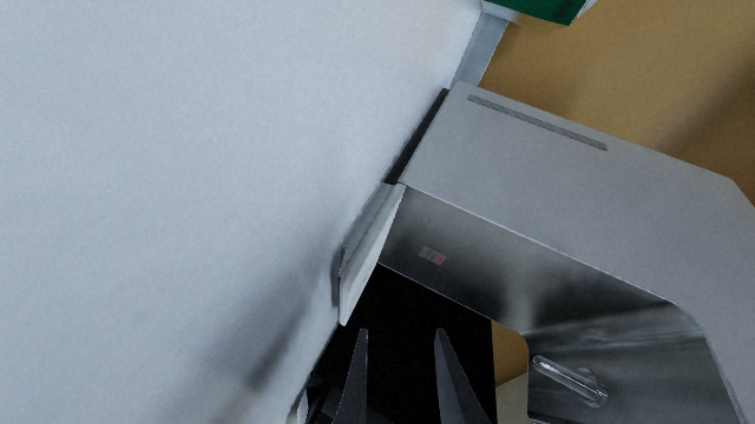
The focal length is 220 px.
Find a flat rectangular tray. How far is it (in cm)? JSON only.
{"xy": [360, 239], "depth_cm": 15.9}
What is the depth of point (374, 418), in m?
0.335
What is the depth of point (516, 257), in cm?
19.7
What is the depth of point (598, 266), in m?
0.169
